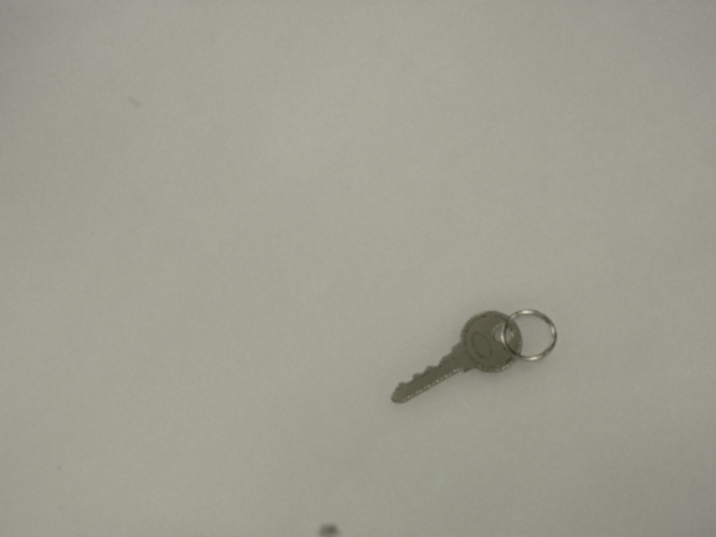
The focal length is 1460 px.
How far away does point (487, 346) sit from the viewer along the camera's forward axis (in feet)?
1.19

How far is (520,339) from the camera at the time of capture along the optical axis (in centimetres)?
36.1

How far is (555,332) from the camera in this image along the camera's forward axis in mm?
360

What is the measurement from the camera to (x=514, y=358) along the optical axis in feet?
1.18

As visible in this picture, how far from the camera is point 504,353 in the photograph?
0.36m

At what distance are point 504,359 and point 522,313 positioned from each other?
0.01 metres

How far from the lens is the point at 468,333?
36.4 centimetres

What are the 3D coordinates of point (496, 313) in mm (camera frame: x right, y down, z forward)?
(34, 11, 365)

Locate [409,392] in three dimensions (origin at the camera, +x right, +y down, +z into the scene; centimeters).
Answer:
(1.3, 3.1, 36.3)

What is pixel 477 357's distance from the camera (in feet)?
1.19

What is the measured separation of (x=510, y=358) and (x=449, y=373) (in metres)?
0.01

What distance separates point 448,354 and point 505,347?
1.4cm

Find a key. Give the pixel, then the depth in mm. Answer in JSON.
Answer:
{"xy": [475, 333], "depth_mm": 364}

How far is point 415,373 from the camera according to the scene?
364mm
